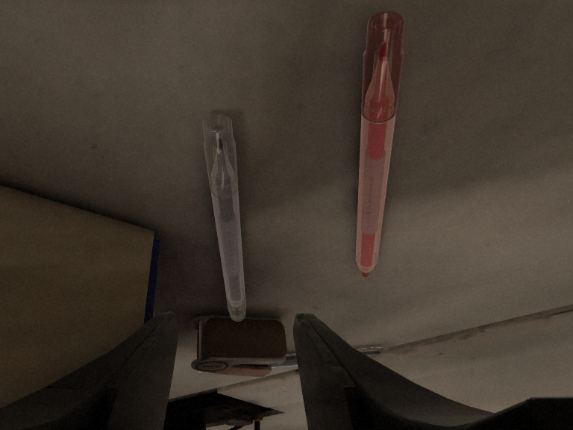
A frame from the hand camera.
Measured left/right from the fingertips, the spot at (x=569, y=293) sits 8 inches right.
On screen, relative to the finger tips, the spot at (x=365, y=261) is higher.
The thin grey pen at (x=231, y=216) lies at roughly 7 inches from the camera.
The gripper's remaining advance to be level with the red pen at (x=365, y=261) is 2 inches.
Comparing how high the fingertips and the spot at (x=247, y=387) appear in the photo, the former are higher.
